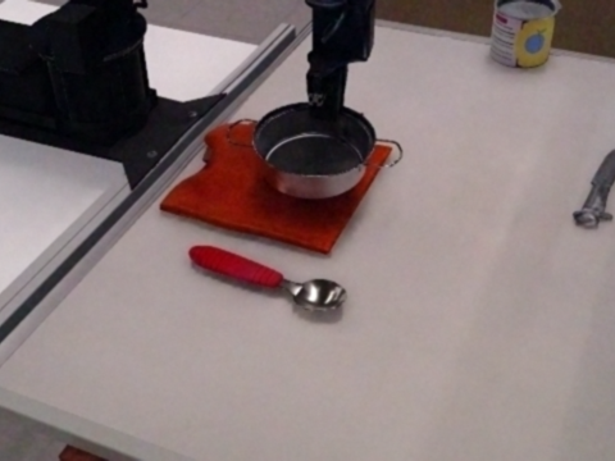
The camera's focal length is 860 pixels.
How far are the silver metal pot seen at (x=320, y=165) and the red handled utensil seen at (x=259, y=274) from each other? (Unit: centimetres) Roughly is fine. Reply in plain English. I'd say 12 cm.
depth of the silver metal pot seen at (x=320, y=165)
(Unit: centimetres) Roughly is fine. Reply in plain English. 72 cm.
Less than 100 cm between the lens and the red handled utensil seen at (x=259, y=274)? Yes.
